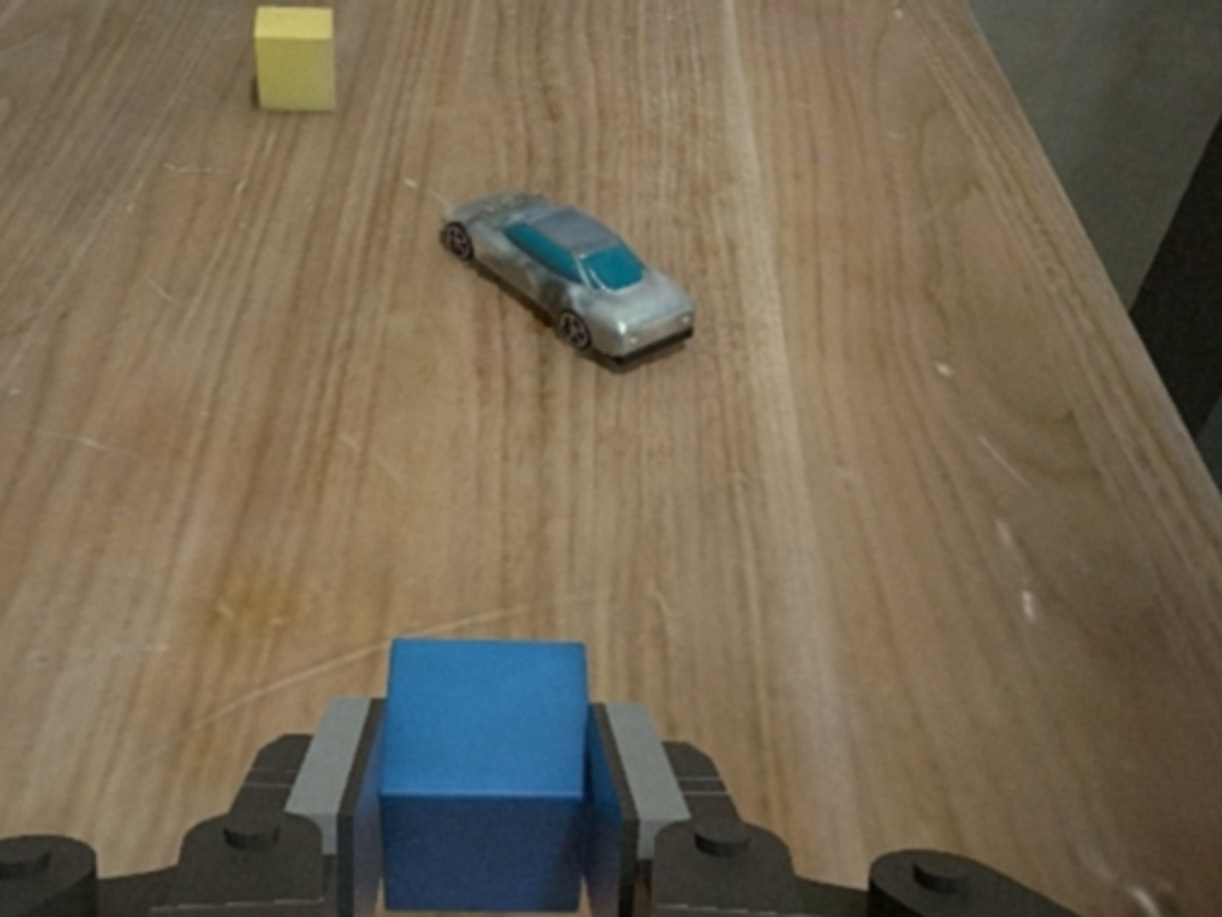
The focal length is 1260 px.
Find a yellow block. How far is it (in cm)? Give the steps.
Position in the image: (287, 68)
Opposite edges: (294, 7), (294, 110)
Apparent span = 110 - 7 = 103 px
Actual span: about 3.5 cm
Depth = focal length * actual span / apparent span = 1260 * 3.5 / 103 = 42.8 cm
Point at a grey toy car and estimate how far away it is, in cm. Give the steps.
Position in the image: (585, 258)
Opposite edges: (541, 306), (603, 226)
Apparent span = sqrt((603 - 541)^2 + (306 - 226)^2) = 101 px
Actual span: about 2.9 cm
Depth = focal length * actual span / apparent span = 1260 * 2.9 / 101 = 36.2 cm
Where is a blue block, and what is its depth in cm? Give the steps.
Position in the image: (482, 759)
Opposite edges: (484, 911), (488, 640)
Apparent span = sqrt((488 - 484)^2 + (911 - 640)^2) = 271 px
Actual span: about 3.5 cm
Depth = focal length * actual span / apparent span = 1260 * 3.5 / 271 = 16.3 cm
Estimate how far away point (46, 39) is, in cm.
46.5
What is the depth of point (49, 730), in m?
0.243
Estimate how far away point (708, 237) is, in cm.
39.7
